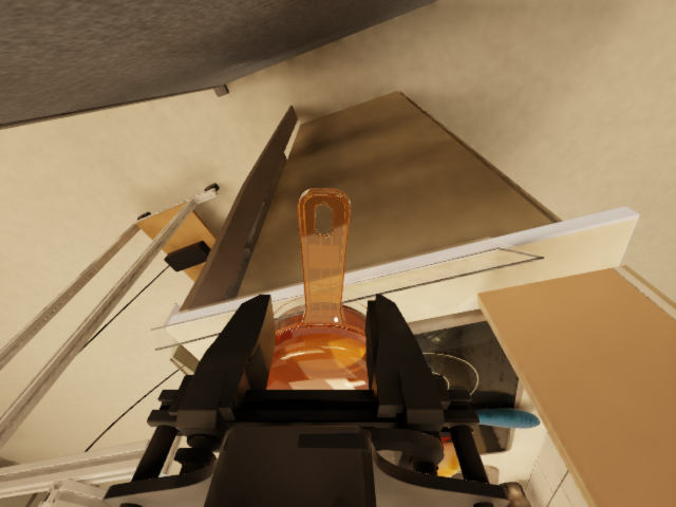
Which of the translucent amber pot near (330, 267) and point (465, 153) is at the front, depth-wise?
the translucent amber pot near (330, 267)
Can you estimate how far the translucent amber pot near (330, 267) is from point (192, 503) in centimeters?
9 cm
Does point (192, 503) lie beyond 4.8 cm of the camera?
yes
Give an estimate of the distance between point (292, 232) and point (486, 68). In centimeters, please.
69 cm
